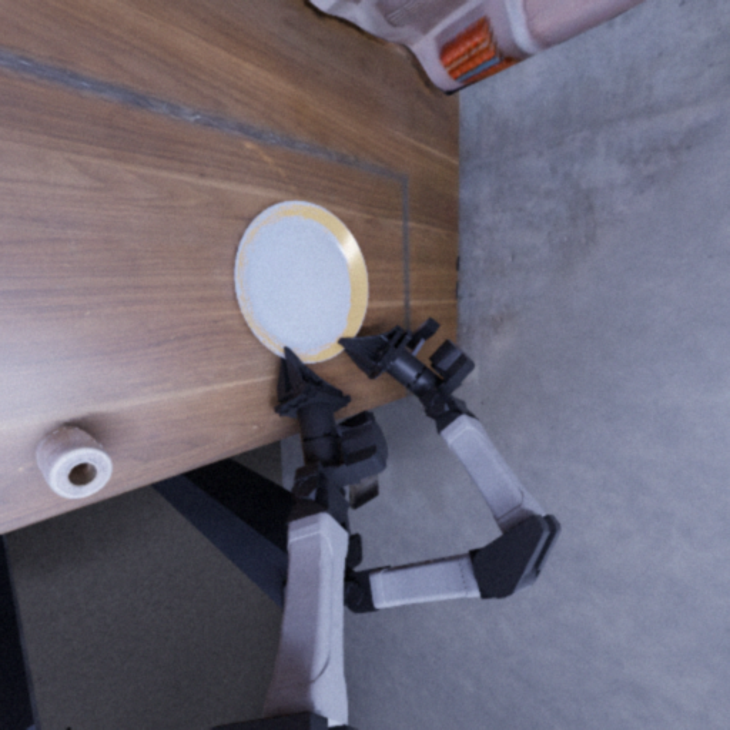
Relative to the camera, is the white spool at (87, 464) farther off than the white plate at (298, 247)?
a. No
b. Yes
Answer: a
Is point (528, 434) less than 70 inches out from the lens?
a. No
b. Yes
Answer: b
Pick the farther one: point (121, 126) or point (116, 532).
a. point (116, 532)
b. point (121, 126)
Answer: a
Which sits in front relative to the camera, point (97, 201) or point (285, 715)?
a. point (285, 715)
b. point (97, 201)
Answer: a
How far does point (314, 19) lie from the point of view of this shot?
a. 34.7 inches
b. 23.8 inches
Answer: b
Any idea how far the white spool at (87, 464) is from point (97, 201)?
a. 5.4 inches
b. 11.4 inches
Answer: b
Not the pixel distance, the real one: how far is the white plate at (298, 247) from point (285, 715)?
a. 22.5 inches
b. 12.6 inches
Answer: a
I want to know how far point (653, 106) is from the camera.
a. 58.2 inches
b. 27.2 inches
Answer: b
